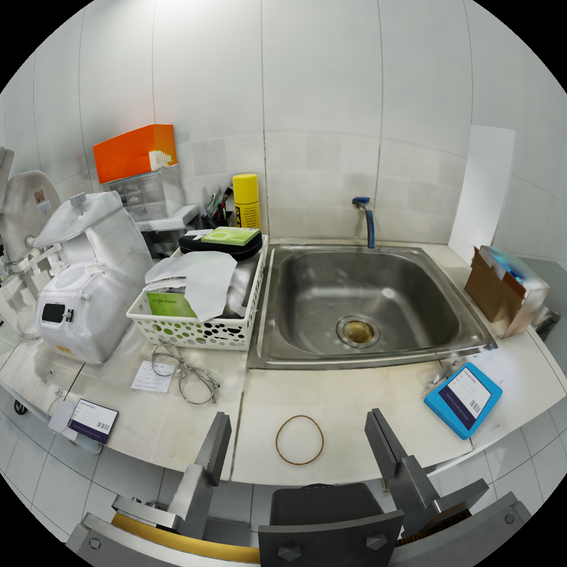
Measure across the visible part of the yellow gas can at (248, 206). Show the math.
Real size ≈ 6.2 cm
Edge pixels: (235, 207), (259, 206)
Size in the image = √((259 − 235)² + (207 − 206)²) = 24 px
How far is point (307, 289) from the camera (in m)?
0.676
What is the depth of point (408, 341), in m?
0.523
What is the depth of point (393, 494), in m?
0.070
